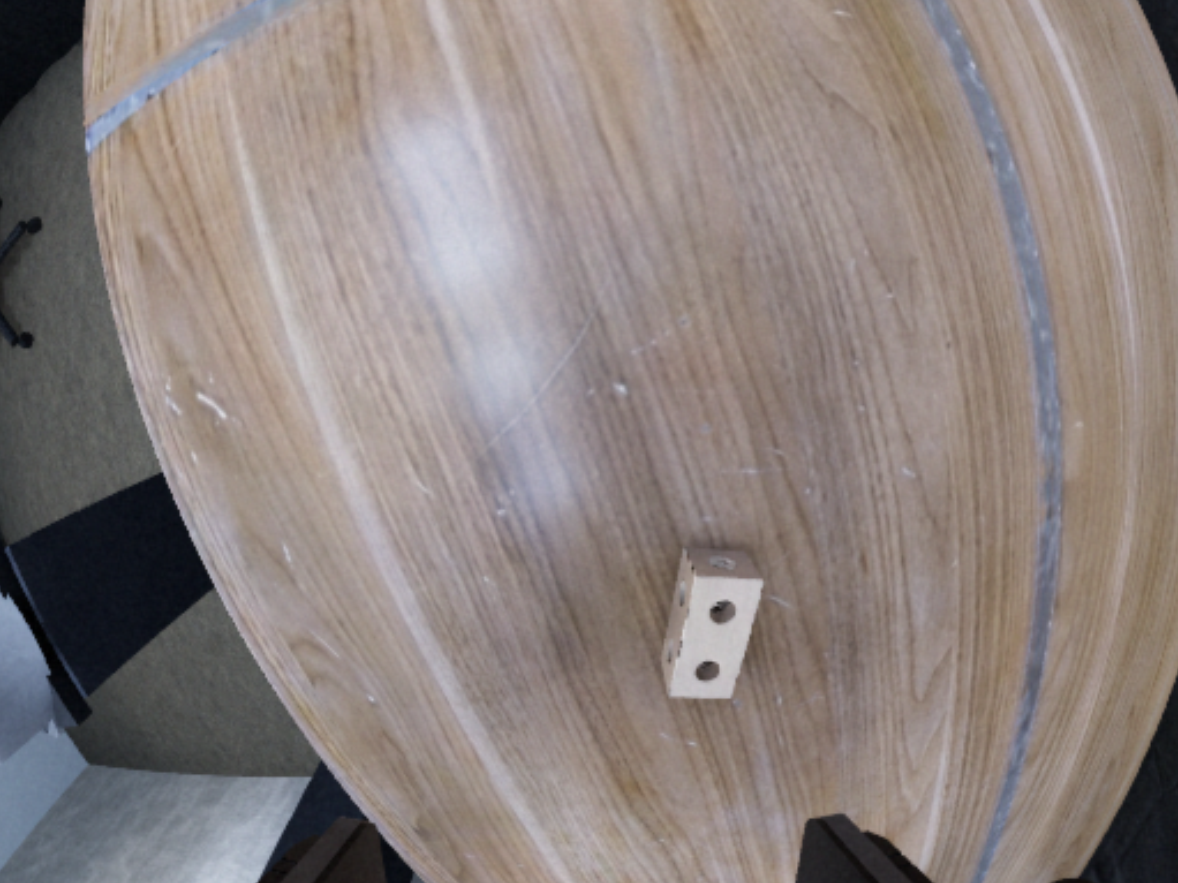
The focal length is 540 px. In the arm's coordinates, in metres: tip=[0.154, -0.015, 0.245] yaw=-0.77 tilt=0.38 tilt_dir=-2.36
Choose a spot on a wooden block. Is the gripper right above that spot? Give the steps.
Wooden block: at (708, 598)
Where the gripper would land: (589, 557)
Offset right in the image ~ 0.049 m
Offset up in the image ~ -0.004 m
Image right, in the arm's axes = (cos(yaw), sin(yaw)) = (cos(-0.77), sin(-0.77)) = (0.718, -0.696)
Image up, in the arm's axes = (-sin(yaw), cos(yaw)) = (0.696, 0.718)
Move = offset right * image right + offset up * image up = 0.049 * (0.718, -0.696) + (-0.004) * (0.696, 0.718) = (0.032, -0.037) m
Goal = tip + move = (0.154, -0.015) + (0.032, -0.037) = (0.186, -0.052) m
Length of the move = sqrt(0.032**2 + (-0.037)**2) = 0.049 m
Lined up (within 0.02 m)? 0.049 >= 0.02, so no
